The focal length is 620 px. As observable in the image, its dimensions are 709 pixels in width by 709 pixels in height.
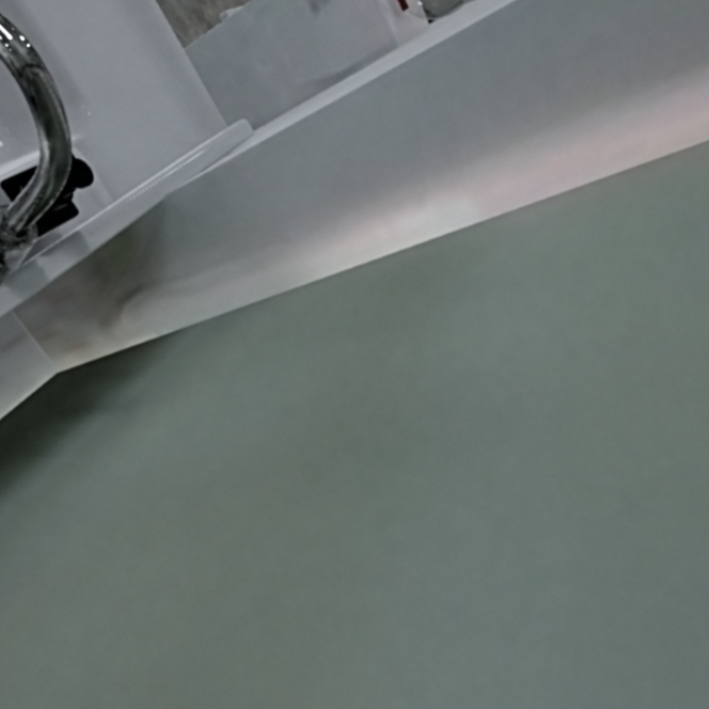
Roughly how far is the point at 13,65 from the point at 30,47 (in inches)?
0.66

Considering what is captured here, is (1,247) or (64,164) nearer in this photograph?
(64,164)

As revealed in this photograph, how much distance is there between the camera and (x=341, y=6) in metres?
1.536

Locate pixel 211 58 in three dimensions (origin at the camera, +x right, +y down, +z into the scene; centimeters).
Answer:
(-39.2, -80.5, 171.1)

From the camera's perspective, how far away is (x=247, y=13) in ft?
5.309

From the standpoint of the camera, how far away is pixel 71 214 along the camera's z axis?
0.625 meters

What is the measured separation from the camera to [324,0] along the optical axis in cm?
154.2

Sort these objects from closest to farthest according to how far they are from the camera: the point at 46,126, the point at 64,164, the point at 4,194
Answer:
the point at 46,126, the point at 64,164, the point at 4,194

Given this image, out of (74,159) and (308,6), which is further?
(308,6)

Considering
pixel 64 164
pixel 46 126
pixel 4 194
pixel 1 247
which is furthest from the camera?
pixel 4 194

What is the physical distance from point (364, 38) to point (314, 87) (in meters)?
0.178

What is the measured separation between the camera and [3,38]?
39.9cm

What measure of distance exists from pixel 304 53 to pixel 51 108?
1.342 metres

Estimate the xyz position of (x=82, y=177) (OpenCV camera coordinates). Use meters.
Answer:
(-0.254, -0.164, 0.570)

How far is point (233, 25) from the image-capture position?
1.646m

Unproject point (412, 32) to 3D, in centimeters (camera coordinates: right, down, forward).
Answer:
(14.4, -82.0, 163.9)

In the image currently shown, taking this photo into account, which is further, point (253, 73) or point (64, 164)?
point (253, 73)

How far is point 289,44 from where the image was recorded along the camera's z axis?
162.2cm

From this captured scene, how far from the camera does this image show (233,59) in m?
1.693

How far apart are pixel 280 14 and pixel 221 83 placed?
10.07 inches

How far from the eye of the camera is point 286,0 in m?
1.570

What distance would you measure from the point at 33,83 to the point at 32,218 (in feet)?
0.440

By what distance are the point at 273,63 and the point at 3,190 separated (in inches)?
49.12
